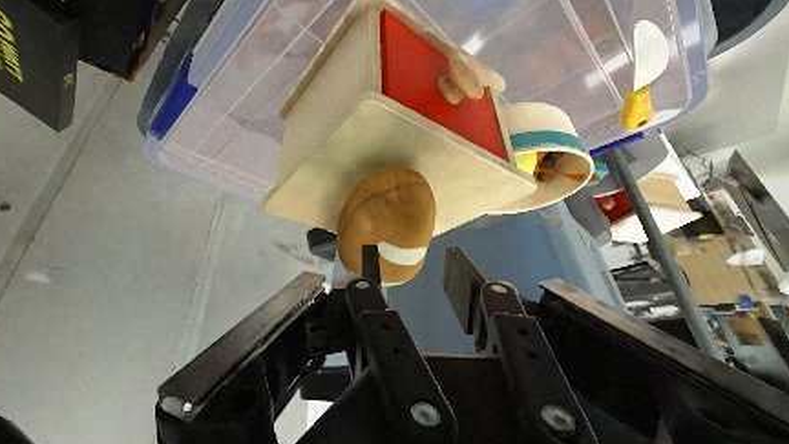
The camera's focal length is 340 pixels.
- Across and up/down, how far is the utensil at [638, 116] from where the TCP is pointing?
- 23.2 centimetres to the right and 6.9 centimetres up, then it's aligned.
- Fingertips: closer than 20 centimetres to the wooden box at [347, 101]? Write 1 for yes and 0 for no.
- 1
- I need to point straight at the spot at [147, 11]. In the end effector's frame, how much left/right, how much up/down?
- To line the gripper up with the spot at [147, 11] in its own frame, it should move 28.2 centimetres to the left and 19.0 centimetres up.
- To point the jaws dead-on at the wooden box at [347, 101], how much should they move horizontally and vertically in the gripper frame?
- The alignment correction needed for the wooden box at [347, 101] in the tool frame is 3.2 centimetres to the left and 7.9 centimetres up.
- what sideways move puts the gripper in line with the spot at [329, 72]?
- My estimate is 4.7 centimetres to the left.
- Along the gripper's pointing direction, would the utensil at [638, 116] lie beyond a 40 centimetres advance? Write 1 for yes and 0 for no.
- 0
